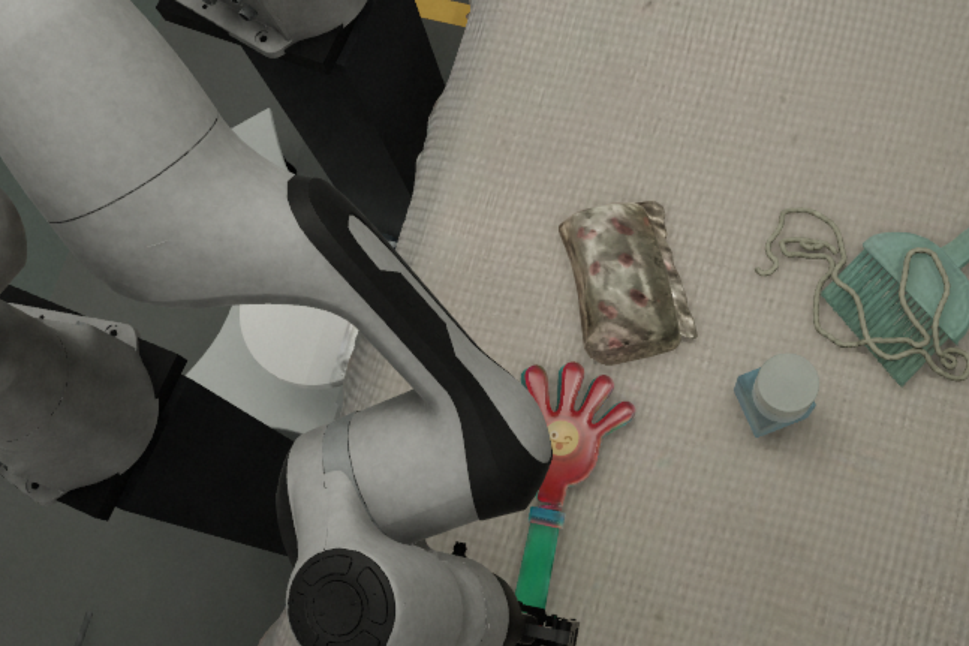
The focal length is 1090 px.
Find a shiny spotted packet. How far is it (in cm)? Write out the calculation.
Pixel: (614, 297)
Edge pixels: (606, 204), (645, 358)
Size in the image = sqrt((645 - 606)^2 + (358 - 204)^2) = 159 px
True size ≈ 14.9 cm
Distance = focal length * true size / size in the image = 1090 * 14.9 / 159 = 102.1 cm
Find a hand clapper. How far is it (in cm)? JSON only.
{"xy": [571, 435], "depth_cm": 98.7}
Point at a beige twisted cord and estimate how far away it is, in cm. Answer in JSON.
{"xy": [819, 330], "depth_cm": 99.6}
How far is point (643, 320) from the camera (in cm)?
99.1
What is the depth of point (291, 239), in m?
0.594
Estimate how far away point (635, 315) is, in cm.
99.2
